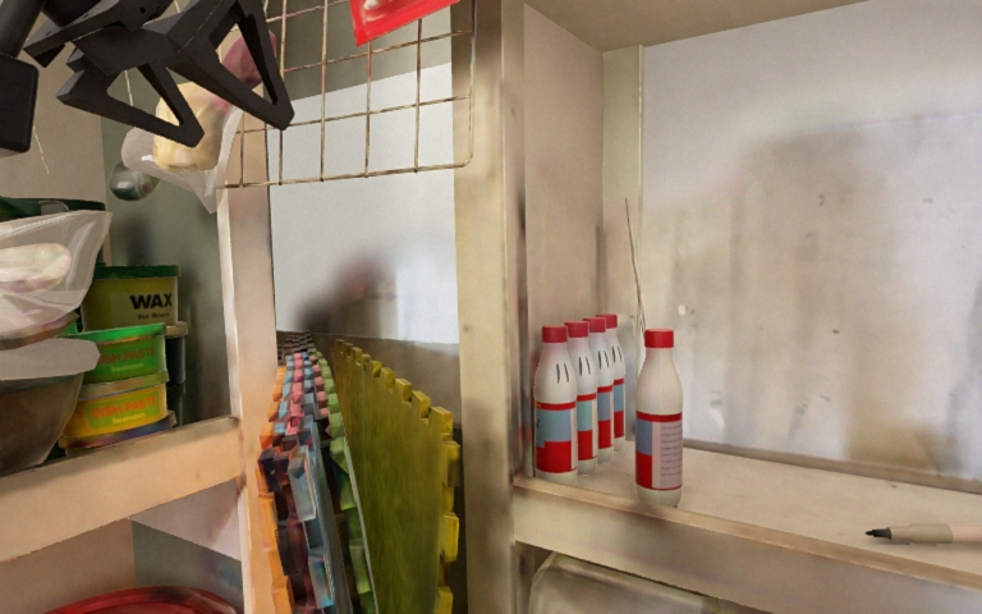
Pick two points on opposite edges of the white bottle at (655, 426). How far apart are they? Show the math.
Actual span ≈ 3.9 cm
Edge pixels: (635, 426), (682, 426)
Apparent span = 682 - 635 = 47 px
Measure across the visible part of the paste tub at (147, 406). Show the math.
Actual span ≈ 4.7 cm
Edge pixels: (109, 381), (119, 430)
Apparent span = √((119 - 109)² + (430 - 381)²) = 50 px
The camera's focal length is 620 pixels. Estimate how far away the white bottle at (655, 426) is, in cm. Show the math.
Distance from the camera = focal length · actual span / apparent span = 620 · 3.9 / 47 = 51.4 cm
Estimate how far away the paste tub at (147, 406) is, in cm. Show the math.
Distance from the camera = focal length · actual span / apparent span = 620 · 4.7 / 50 = 58.3 cm
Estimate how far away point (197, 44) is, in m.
0.30
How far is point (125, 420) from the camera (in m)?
0.57
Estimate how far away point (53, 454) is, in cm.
60.3
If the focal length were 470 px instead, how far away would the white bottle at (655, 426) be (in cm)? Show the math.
Distance from the camera = focal length · actual span / apparent span = 470 · 3.9 / 47 = 39.0 cm
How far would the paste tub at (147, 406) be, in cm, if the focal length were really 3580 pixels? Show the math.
Distance from the camera = focal length · actual span / apparent span = 3580 · 4.7 / 50 = 336.5 cm
